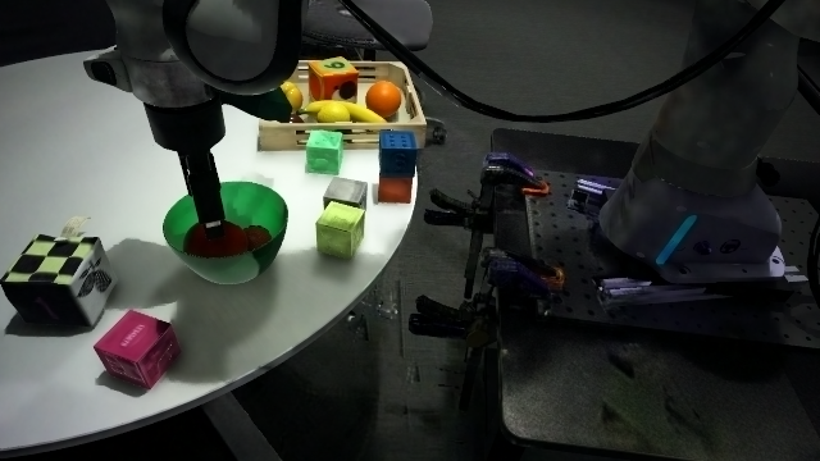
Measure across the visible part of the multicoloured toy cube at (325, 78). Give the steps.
True size ≈ 10.1 cm
Edges: (308, 78), (357, 80)
Size in the image = √((357 − 308)² + (80 − 78)²) = 49 px
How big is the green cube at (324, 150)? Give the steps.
True size ≈ 7.6 cm
Edges: (324, 130), (324, 173)
Size in the image = 173 − 130 = 43 px
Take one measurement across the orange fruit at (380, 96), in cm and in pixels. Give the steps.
True size ≈ 6.8 cm
Edges: (369, 89), (398, 107)
Size in the image = √((398 − 369)² + (107 − 89)²) = 34 px
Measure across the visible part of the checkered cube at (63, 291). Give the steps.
True size ≈ 11.9 cm
Edges: (37, 234), (79, 326)
Size in the image = √((79 − 37)² + (326 − 234)²) = 101 px
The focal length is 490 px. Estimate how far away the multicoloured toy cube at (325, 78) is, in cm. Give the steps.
Distance = focal length × true size / size in the image = 490 × 10.1 / 49 = 101.0 cm
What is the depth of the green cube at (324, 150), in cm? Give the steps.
Distance = focal length × true size / size in the image = 490 × 7.6 / 43 = 86.6 cm
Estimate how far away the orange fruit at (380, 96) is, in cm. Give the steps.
Distance = focal length × true size / size in the image = 490 × 6.8 / 34 = 98.0 cm
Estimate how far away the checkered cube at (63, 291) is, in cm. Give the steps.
Distance = focal length × true size / size in the image = 490 × 11.9 / 101 = 57.7 cm
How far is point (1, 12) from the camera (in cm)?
135.9
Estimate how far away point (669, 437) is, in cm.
49.3
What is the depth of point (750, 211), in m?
0.56
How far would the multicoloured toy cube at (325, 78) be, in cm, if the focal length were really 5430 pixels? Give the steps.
Distance = focal length × true size / size in the image = 5430 × 10.1 / 49 = 1119.2 cm
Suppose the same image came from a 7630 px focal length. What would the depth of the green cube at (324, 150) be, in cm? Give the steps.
Distance = focal length × true size / size in the image = 7630 × 7.6 / 43 = 1348.6 cm
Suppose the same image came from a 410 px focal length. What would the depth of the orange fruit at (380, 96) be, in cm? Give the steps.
Distance = focal length × true size / size in the image = 410 × 6.8 / 34 = 82.0 cm
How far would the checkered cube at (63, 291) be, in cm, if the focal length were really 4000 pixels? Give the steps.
Distance = focal length × true size / size in the image = 4000 × 11.9 / 101 = 471.3 cm
